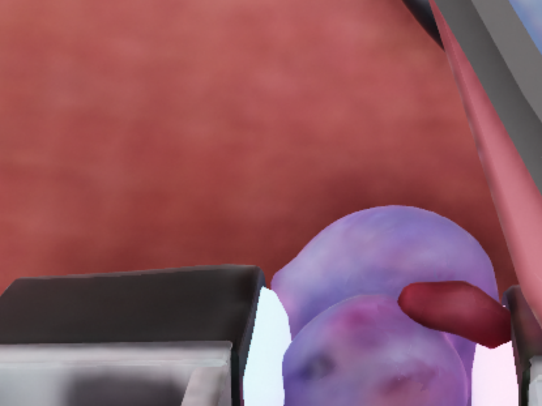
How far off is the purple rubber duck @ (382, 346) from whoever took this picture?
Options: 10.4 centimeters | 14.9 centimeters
14.9 centimeters
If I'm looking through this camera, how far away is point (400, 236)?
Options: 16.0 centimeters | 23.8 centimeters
16.0 centimeters
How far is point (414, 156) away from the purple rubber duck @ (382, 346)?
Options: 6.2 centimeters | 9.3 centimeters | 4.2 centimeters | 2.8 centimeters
4.2 centimeters
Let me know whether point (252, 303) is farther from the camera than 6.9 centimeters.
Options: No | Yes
Yes
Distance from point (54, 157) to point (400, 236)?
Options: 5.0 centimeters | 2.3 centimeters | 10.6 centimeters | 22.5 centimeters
5.0 centimeters
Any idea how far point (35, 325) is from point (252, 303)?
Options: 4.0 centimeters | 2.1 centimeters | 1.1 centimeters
2.1 centimeters
